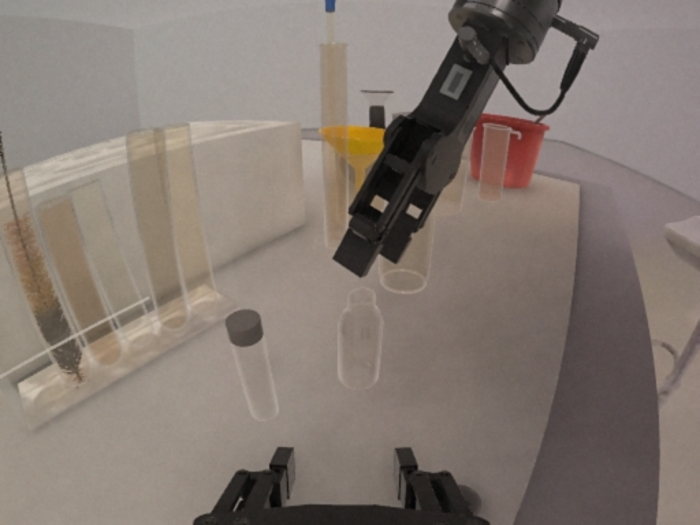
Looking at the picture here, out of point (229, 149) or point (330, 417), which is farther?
point (229, 149)

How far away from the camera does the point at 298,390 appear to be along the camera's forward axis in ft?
0.828

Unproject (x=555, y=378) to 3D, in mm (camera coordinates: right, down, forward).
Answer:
(167, 94, 250)

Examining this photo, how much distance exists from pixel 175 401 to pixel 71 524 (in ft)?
0.408

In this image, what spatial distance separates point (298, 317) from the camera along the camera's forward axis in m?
0.331

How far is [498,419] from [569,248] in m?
0.351

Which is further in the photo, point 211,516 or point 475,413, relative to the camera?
point 475,413

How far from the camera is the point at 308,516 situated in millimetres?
93

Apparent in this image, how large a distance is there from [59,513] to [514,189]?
2.824ft

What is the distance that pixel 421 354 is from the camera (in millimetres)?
285

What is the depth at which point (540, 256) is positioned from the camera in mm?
440

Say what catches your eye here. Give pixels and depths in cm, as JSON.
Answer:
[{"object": "clear glass container", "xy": [354, 357], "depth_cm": 23.6}, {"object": "tall clear cylinder", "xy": [331, 160], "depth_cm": 40.2}, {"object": "clear glass test tube", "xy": [152, 172], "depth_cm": 22.6}, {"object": "clear vial", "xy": [254, 393], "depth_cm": 20.8}]

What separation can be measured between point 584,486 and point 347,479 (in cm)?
15.4

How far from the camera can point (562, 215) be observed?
23.09 inches

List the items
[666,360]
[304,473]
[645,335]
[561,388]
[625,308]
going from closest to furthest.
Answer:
1. [304,473]
2. [561,388]
3. [645,335]
4. [625,308]
5. [666,360]

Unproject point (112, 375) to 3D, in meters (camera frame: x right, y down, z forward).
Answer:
(-0.199, 0.095, 0.247)

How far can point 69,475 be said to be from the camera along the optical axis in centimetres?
16.1

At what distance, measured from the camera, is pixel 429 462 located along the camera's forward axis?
196 mm
